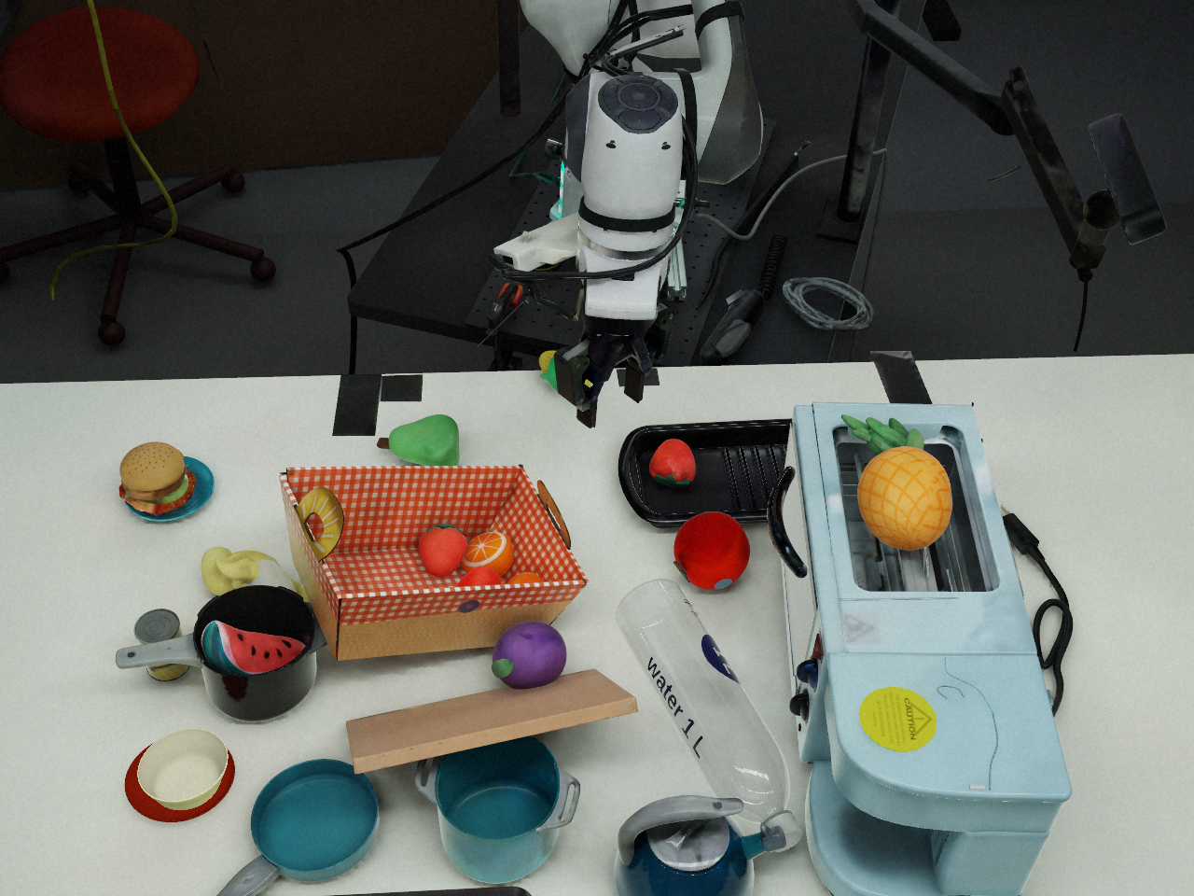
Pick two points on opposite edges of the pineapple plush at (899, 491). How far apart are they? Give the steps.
True size ≈ 8.2 cm
Edge pixels: (858, 500), (949, 482)
Size in the image = √((949 − 858)² + (500 − 482)²) = 93 px
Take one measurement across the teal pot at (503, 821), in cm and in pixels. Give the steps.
True size ≈ 12.4 cm
Edge pixels: (440, 826), (579, 795)
Size in the image = √((579 − 440)² + (826 − 795)²) = 142 px
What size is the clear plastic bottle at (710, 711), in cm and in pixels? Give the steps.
True size ≈ 26.5 cm
Edge pixels: (636, 587), (772, 814)
Size in the image = √((772 − 636)² + (814 − 587)²) = 265 px
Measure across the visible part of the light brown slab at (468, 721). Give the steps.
True size ≈ 25.1 cm
Edge pixels: (349, 747), (623, 689)
Size in the image = √((623 − 349)² + (747 − 689)²) = 280 px
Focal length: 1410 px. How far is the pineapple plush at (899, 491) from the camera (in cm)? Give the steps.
Depth = focal length × true size ÷ size in the image = 1410 × 8.2 ÷ 93 = 124.3 cm
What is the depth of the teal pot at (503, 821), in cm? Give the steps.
Depth = focal length × true size ÷ size in the image = 1410 × 12.4 ÷ 142 = 123.1 cm
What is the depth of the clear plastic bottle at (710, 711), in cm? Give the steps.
Depth = focal length × true size ÷ size in the image = 1410 × 26.5 ÷ 265 = 141.0 cm
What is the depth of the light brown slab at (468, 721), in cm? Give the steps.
Depth = focal length × true size ÷ size in the image = 1410 × 25.1 ÷ 280 = 126.4 cm
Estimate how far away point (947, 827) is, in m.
1.142
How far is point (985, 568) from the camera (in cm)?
129.0
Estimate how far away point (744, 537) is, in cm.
147.8
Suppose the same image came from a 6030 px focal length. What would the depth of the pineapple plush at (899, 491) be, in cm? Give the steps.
Depth = focal length × true size ÷ size in the image = 6030 × 8.2 ÷ 93 = 531.7 cm
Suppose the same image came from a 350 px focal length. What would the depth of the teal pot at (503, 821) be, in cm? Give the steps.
Depth = focal length × true size ÷ size in the image = 350 × 12.4 ÷ 142 = 30.6 cm
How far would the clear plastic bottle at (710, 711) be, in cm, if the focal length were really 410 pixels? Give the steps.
Depth = focal length × true size ÷ size in the image = 410 × 26.5 ÷ 265 = 41.0 cm
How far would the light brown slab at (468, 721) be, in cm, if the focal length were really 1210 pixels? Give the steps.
Depth = focal length × true size ÷ size in the image = 1210 × 25.1 ÷ 280 = 108.5 cm
